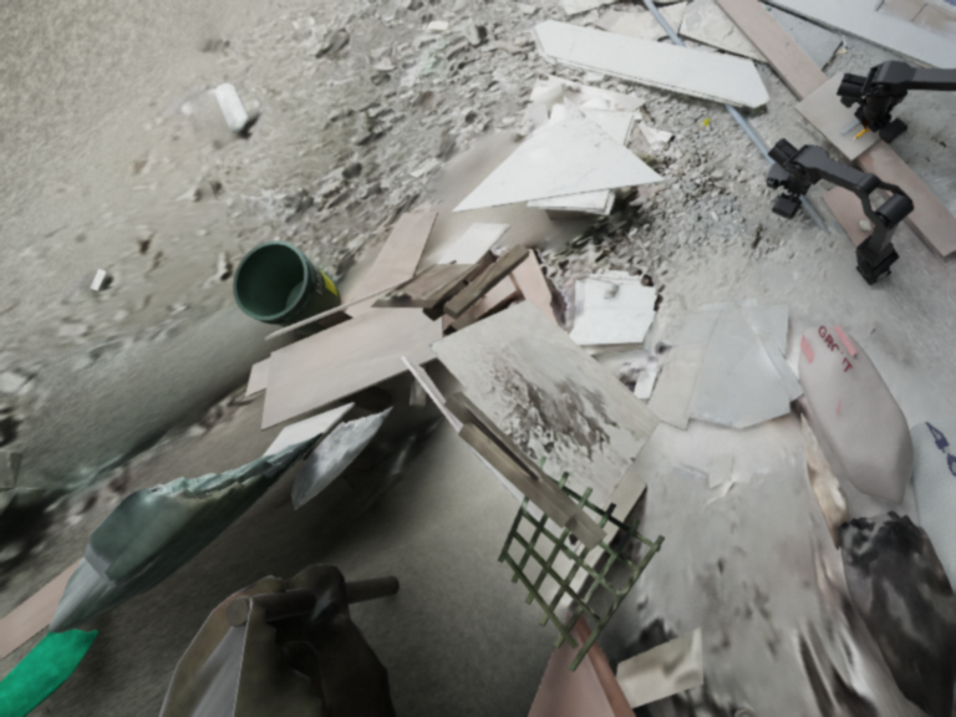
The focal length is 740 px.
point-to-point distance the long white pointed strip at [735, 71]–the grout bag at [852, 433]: 1.1 metres
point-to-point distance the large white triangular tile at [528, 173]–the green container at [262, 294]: 1.0 metres
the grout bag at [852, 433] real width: 0.2 metres
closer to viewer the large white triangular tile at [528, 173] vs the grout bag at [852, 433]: the grout bag
